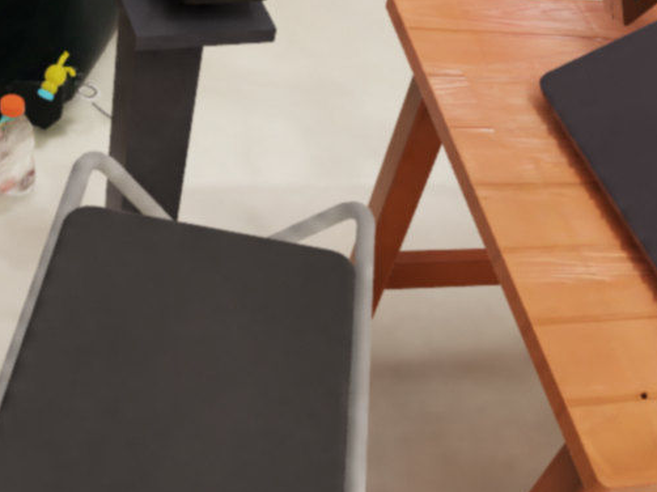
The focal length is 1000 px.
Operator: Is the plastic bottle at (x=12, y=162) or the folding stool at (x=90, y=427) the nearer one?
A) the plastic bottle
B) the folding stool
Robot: B
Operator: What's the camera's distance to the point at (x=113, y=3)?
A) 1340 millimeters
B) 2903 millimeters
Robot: A
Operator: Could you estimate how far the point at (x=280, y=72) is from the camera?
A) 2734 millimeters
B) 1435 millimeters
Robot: B
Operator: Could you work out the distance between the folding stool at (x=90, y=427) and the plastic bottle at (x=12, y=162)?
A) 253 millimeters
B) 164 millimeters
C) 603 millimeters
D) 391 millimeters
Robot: C
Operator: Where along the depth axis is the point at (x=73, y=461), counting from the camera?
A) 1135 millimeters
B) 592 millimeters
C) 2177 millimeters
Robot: B
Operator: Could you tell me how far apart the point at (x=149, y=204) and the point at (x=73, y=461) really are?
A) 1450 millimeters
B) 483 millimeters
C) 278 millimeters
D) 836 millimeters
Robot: C
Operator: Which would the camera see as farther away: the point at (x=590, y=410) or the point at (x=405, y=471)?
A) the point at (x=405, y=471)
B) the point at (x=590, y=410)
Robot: A
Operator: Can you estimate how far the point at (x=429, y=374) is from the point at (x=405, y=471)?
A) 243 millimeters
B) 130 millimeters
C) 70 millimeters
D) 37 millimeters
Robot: B
